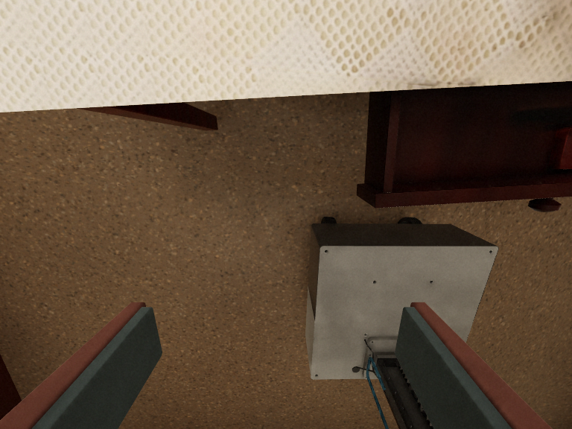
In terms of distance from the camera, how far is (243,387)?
137.8 cm

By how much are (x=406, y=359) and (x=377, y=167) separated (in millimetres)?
205

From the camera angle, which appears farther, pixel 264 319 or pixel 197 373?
pixel 197 373

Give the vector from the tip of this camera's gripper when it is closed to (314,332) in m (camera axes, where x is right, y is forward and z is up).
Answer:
(0.102, 0.677, -0.378)

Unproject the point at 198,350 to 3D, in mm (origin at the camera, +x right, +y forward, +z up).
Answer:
(-511, 1274, -794)

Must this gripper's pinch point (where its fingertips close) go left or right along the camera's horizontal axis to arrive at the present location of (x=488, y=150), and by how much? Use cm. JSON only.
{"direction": "right", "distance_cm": 24.3}

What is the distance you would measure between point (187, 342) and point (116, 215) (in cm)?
79.8

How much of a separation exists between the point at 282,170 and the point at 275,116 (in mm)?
219

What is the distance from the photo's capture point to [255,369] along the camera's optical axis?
1.33 m

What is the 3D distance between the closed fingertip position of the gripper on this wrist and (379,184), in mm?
196

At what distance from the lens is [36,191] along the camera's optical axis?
0.97 metres

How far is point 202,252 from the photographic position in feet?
3.54

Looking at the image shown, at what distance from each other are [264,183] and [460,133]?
0.79 metres

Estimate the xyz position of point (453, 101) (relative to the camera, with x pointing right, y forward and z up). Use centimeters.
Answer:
(18.6, 24.2, 12.5)

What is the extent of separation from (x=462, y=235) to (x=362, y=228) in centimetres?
32.9

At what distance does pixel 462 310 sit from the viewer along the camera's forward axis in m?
0.75

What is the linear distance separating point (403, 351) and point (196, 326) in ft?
4.59

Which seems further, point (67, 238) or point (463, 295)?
point (67, 238)

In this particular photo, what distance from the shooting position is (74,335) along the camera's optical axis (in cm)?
121.9

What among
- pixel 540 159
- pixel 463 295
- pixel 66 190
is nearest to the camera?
pixel 540 159

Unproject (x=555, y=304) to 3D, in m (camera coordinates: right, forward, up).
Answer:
(1.522, 1.232, -0.511)

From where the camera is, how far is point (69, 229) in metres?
1.02

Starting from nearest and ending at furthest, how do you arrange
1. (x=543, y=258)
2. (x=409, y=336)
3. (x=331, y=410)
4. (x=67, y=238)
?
(x=409, y=336)
(x=67, y=238)
(x=543, y=258)
(x=331, y=410)

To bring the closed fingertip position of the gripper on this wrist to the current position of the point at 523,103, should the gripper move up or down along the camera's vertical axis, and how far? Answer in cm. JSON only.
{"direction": "up", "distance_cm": 15.8}

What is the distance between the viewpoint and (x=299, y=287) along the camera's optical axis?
1155 millimetres

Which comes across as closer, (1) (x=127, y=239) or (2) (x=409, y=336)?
(2) (x=409, y=336)

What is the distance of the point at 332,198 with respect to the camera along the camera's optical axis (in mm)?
1009
